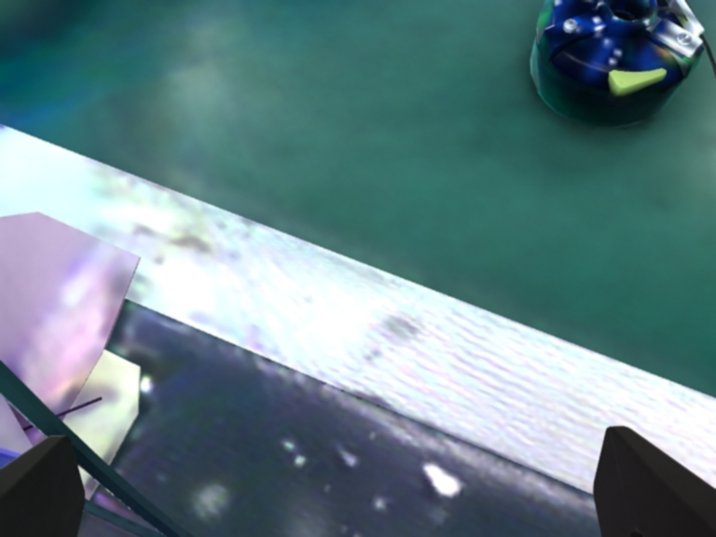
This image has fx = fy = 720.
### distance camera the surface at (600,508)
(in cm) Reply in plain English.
The distance from the camera to the surface at (600,508) is 11.0 centimeters.

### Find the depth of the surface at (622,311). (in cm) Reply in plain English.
The camera sees the surface at (622,311) at a depth of 28.0 centimeters.

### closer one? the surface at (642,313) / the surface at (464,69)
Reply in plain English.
Comparing the surface at (642,313) and the surface at (464,69), the smaller distance from the camera belongs to the surface at (642,313).

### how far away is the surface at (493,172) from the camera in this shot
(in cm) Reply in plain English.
The range from the camera to the surface at (493,172) is 30.5 centimeters.

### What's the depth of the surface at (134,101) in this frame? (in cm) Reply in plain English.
Looking through the camera, the surface at (134,101) is about 32.5 centimeters away.

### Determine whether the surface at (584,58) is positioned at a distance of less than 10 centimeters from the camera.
No.

